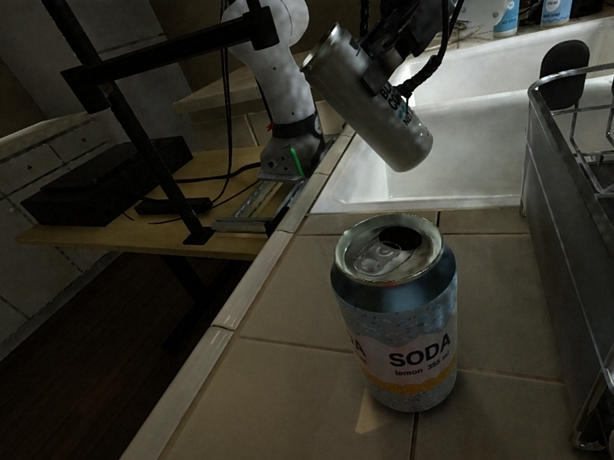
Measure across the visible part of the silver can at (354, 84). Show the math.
Physical size ≈ 16.3 cm
Edges: (316, 44), (425, 158)
Size in the image = √((425 - 316)² + (158 - 44)²) = 158 px
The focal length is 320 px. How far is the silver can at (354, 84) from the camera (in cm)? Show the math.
Distance = focal length × physical size / size in the image = 320 × 16.3 / 158 = 33.0 cm
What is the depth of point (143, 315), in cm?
184.3
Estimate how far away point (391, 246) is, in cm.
16.4
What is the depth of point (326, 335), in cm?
28.0
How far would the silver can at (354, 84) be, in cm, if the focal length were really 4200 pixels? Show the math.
Distance = focal length × physical size / size in the image = 4200 × 16.3 / 158 = 433.3 cm
